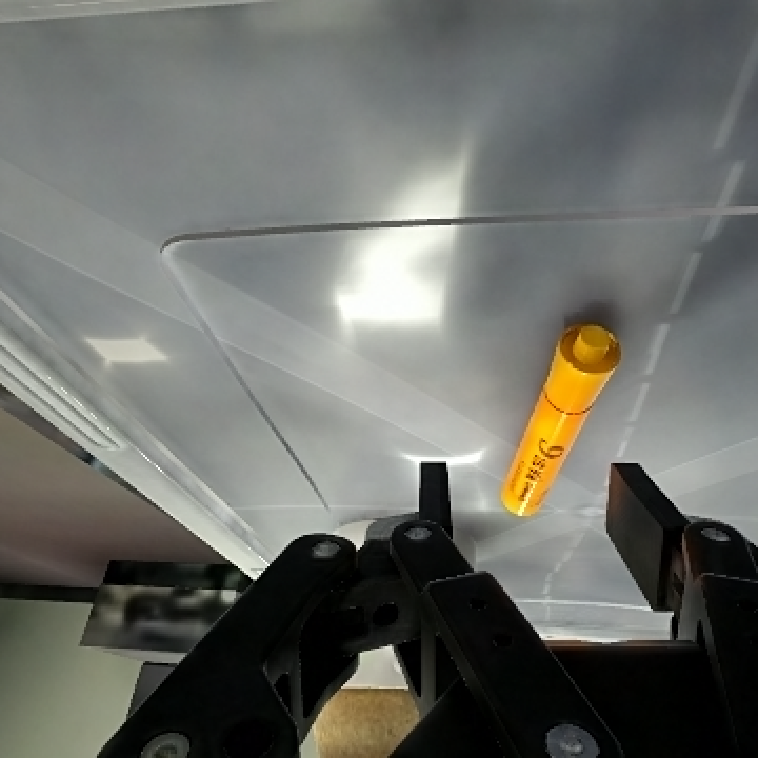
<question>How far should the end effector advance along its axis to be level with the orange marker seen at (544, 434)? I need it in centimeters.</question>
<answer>around 4.0 cm</answer>
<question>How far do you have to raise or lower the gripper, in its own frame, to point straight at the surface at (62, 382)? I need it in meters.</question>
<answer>up: 0.020 m</answer>
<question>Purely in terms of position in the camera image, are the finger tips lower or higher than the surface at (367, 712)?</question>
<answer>higher</answer>
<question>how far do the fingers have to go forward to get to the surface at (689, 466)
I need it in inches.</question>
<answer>around 3.2 in</answer>
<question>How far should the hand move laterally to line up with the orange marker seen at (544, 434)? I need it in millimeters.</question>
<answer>right: 14 mm</answer>
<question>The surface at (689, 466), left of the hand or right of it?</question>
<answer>right</answer>
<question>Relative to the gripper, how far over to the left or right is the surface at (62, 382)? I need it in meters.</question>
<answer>left: 0.155 m</answer>
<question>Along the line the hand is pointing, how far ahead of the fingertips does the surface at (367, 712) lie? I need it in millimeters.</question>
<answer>around 74 mm</answer>
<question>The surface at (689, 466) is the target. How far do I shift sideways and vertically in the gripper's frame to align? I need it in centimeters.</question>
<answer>right: 8.6 cm, then down: 2.8 cm</answer>
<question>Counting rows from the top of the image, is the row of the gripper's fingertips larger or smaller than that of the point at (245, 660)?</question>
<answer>smaller</answer>
